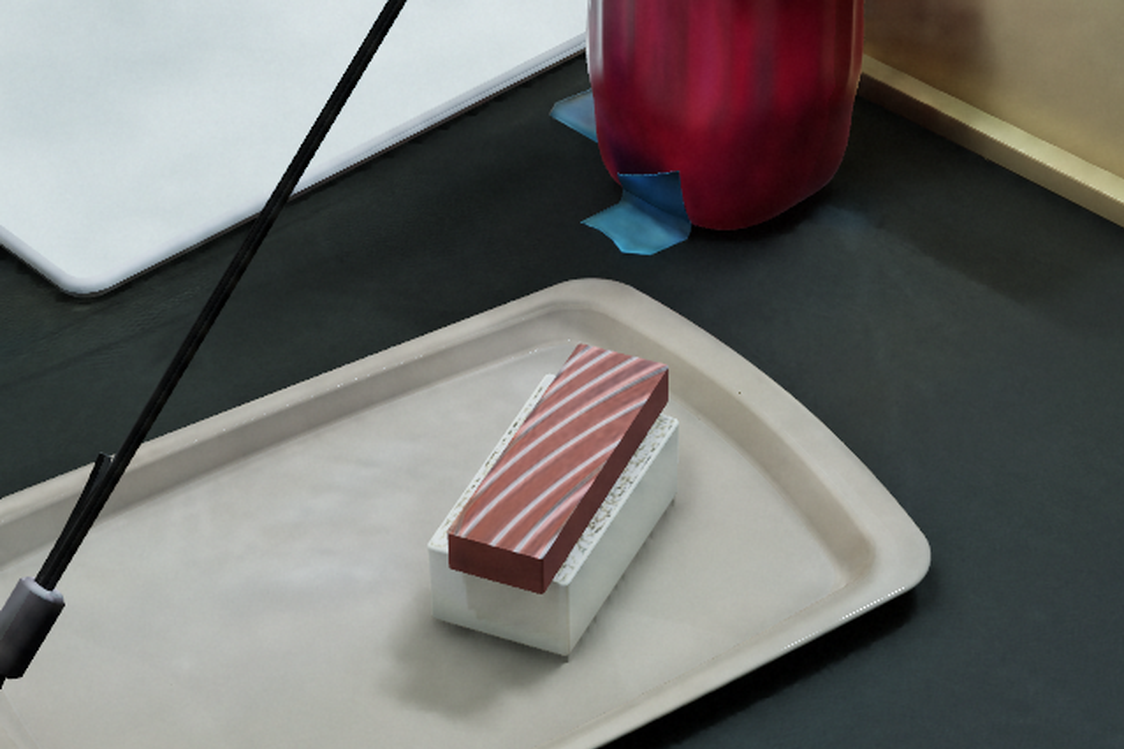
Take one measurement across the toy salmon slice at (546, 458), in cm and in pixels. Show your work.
True size: about 2.6 cm
Opposite edges: (513, 437), (605, 497)
Apparent size = sqrt((605 - 513)^2 + (497 - 437)^2) = 110 px
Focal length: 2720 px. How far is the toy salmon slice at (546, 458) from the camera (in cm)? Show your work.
Distance = focal length * true size / apparent size = 2720 * 2.6 / 110 = 64.3 cm
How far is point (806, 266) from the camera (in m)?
0.76
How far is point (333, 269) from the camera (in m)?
0.75
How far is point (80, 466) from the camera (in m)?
0.69
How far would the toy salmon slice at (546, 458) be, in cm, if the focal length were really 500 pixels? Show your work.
Distance = focal length * true size / apparent size = 500 * 2.6 / 110 = 11.8 cm
